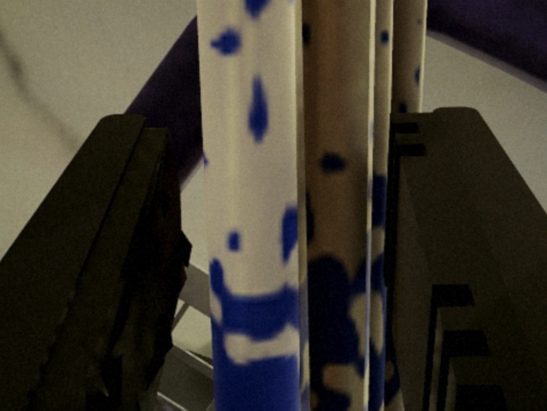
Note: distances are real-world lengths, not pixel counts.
A straight line from the spot at pixel (342, 118) to the spot at pixel (106, 231) would be 2.5 centimeters long.
The depth of the spot at pixel (326, 155) is 6.8 centimeters.
Going straight from the spot at pixel (332, 330) to the spot at pixel (120, 304) covers 2.9 centimeters.
